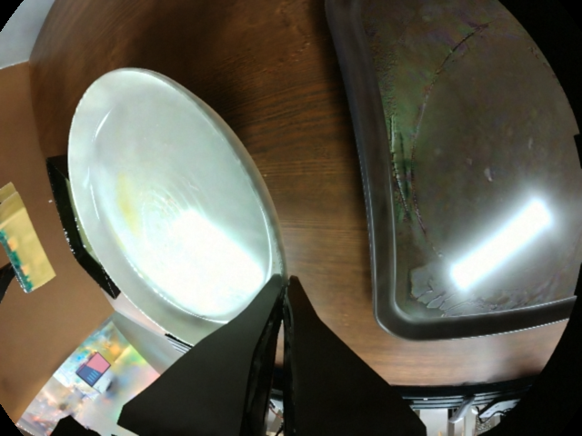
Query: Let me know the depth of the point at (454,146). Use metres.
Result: 0.116m
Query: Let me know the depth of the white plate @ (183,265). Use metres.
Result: 0.139m
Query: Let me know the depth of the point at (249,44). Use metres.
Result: 0.131m
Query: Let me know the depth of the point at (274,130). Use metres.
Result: 0.156m
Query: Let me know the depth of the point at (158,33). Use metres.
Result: 0.142m
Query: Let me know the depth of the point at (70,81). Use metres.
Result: 0.208m
